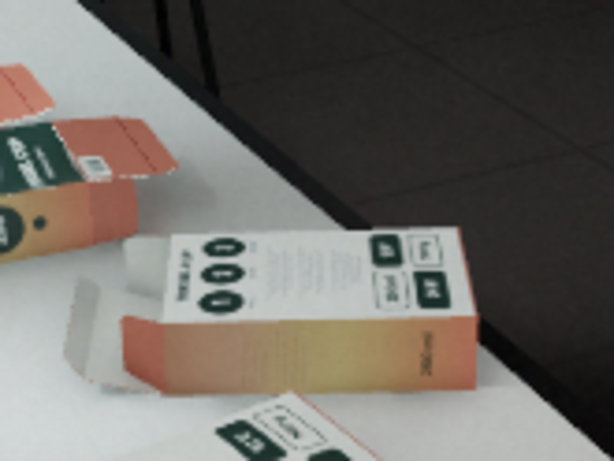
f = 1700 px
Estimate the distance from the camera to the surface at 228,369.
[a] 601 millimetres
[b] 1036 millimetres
b
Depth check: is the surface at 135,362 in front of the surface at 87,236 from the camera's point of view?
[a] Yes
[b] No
a
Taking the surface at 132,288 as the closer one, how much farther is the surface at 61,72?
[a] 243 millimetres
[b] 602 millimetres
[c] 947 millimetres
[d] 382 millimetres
d
